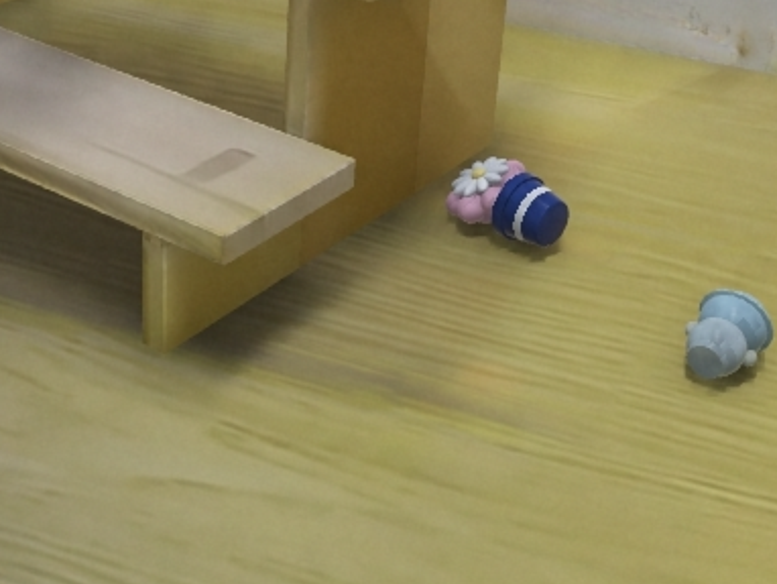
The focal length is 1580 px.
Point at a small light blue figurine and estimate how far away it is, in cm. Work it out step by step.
Position in the image: (716, 342)
Edges: (685, 333), (772, 333)
Span in pixels = 772 − 685 = 87 px
True span ≈ 2.7 cm
Distance = focal length × true span ÷ span in pixels = 1580 × 2.7 ÷ 87 = 49.0 cm
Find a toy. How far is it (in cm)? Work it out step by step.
Position in the image: (497, 196)
Edges: (460, 179), (567, 221)
Span in pixels = √((567 − 460)² + (221 − 179)²) = 115 px
True span ≈ 4.0 cm
Distance = focal length × true span ÷ span in pixels = 1580 × 4.0 ÷ 115 = 55.0 cm
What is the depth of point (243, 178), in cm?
45.2
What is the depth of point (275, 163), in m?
0.462
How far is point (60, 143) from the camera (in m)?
0.465
